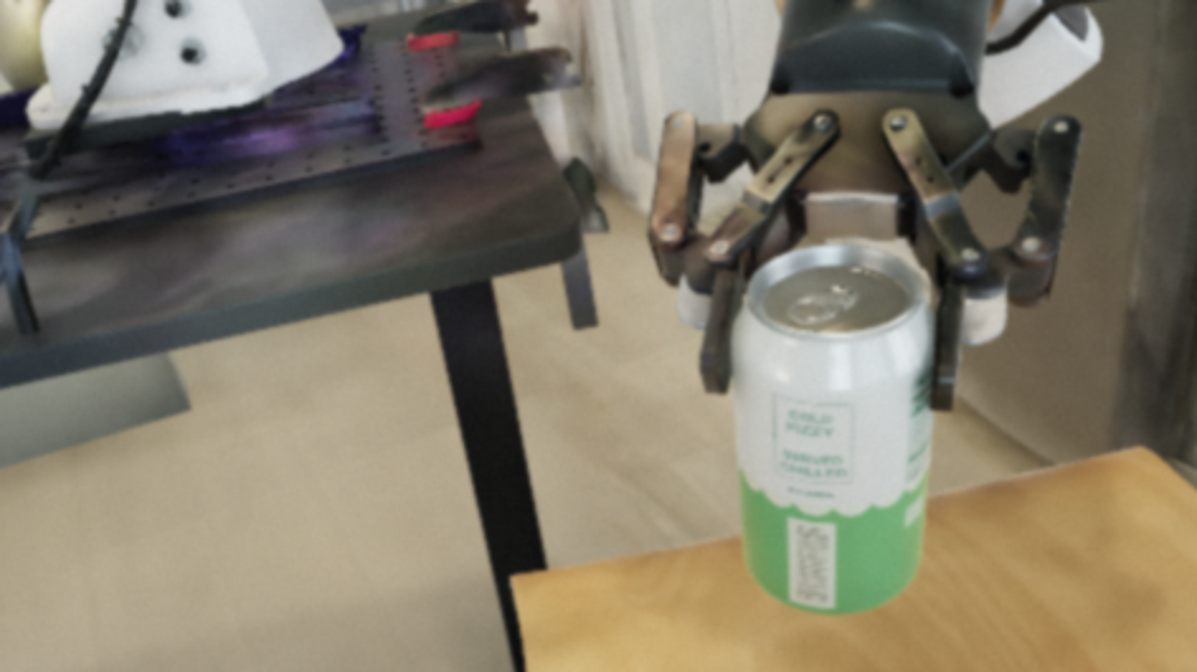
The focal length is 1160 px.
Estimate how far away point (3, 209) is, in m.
0.775
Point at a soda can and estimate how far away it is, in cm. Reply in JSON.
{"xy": [845, 396], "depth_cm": 34.7}
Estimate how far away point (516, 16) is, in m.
0.947
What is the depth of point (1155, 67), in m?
1.156
